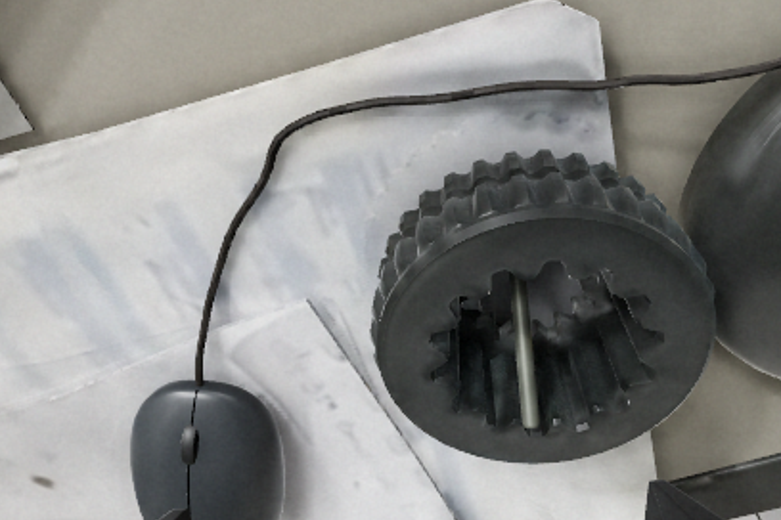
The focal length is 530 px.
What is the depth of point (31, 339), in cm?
19.6
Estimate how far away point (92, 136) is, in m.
0.158
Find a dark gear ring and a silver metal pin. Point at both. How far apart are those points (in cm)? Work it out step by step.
Dark gear ring: pixel (640, 369), depth ≈ 15.6 cm
Silver metal pin: pixel (521, 350), depth ≈ 16.0 cm
Difference in the image plane ≈ 3.4 cm
Depth difference = 16.0 - 15.6 = 0.4 cm
Total distance = √(difference in the image plane² + depth difference²) = √(3.4² + 0.4²) = 3.4 cm
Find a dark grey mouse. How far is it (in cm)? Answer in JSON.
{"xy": [194, 436], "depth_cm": 18.7}
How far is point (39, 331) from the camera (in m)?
0.194
